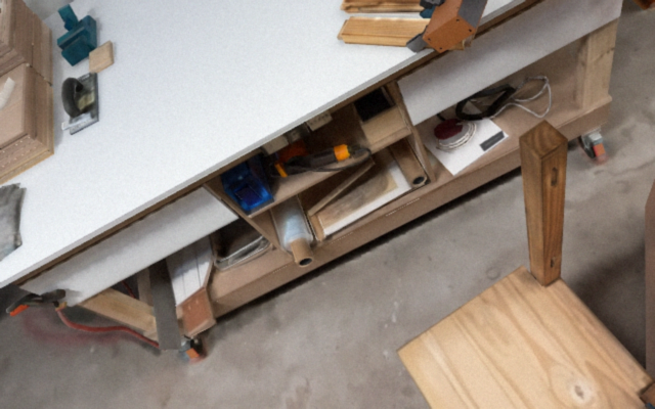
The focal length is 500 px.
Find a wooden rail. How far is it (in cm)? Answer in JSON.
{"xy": [382, 33], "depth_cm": 99.0}
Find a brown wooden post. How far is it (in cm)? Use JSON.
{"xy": [544, 161], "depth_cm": 66.0}
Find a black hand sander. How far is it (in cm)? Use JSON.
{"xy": [78, 98], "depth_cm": 130.6}
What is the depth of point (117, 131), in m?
1.20
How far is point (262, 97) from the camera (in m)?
1.07
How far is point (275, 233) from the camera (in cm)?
153.7
